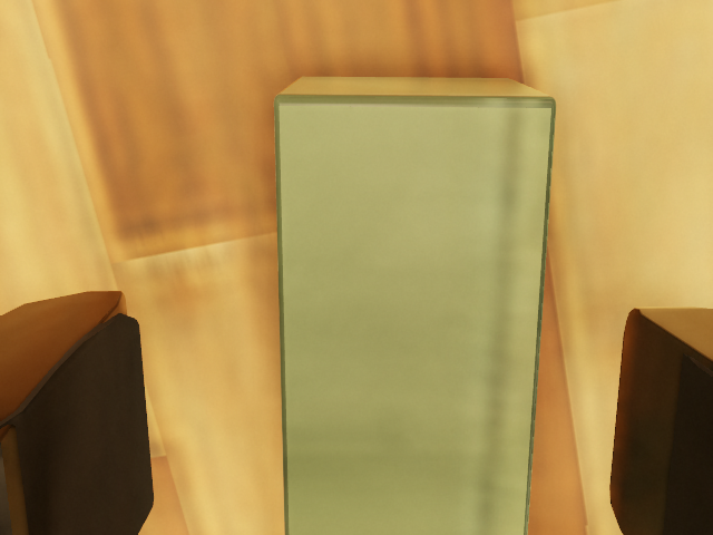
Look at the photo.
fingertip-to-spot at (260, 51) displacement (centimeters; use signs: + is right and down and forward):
(-2, -4, 3)
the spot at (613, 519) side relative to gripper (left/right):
right
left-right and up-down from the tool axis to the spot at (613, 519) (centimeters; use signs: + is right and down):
(4, 3)
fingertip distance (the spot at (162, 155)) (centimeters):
5
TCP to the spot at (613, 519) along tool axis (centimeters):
3
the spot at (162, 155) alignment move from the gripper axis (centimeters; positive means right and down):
(-3, -2)
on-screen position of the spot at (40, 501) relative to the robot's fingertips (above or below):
below
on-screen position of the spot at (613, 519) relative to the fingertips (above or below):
below
